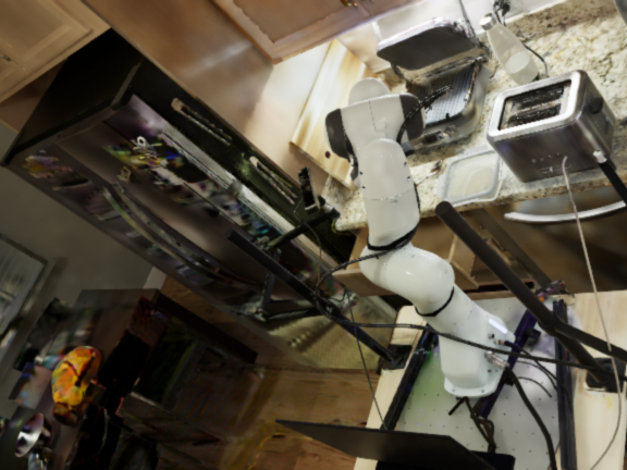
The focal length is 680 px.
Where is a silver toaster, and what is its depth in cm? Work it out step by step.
Location: (564, 101)
Edge pixels: (492, 145), (612, 111)
Span in pixels = sqrt((612 - 492)**2 + (145 - 111)**2) = 125 px
Real span ~ 31.3 cm
Depth = focal length * real span / span in pixels = 680 * 31.3 / 125 = 170.3 cm
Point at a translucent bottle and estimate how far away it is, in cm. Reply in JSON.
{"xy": [523, 70], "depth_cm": 201.9}
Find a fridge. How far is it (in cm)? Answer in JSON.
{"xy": [150, 188], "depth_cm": 222.8}
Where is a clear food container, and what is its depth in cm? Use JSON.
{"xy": [486, 178], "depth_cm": 190.2}
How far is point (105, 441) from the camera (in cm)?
300.7
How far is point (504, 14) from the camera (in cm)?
211.9
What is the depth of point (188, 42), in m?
2.033
